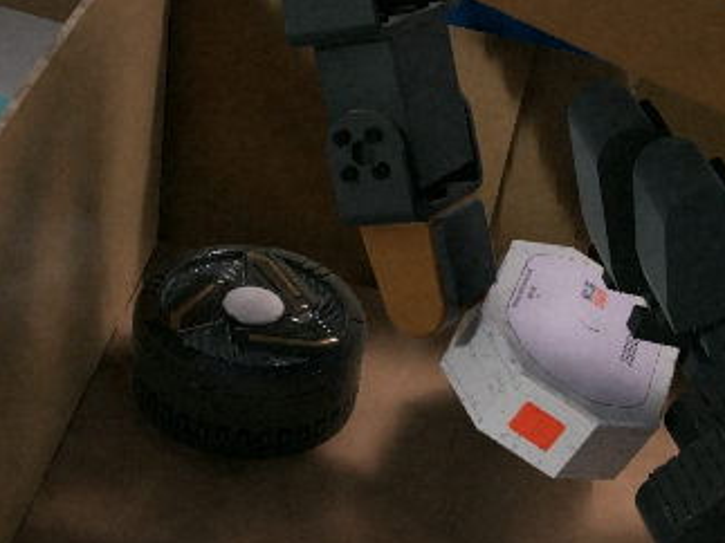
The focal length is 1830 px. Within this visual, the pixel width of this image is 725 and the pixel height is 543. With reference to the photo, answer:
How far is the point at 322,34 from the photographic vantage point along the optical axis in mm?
403

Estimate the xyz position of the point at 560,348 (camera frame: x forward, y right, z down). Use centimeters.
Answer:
(43.2, 4.7, 1.8)

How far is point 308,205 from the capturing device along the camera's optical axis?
51.3 centimetres

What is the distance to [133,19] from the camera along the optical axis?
17.78 inches

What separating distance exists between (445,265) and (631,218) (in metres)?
0.098

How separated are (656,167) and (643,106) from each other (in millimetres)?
32

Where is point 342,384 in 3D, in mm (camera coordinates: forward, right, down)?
(458, -5, 28)

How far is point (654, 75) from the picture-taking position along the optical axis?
0.269 m

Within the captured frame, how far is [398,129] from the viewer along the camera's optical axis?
1.339 ft

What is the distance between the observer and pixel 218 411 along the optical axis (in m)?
0.448

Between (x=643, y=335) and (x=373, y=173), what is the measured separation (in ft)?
0.314

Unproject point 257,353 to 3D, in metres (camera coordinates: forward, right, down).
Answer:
(0.453, -0.026, 0.020)

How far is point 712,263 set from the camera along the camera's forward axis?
29.7cm

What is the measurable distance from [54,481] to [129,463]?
19mm

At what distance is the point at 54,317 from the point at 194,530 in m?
0.060

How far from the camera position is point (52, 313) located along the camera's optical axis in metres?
0.426

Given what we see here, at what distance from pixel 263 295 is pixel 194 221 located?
0.061 metres

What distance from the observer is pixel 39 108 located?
389mm
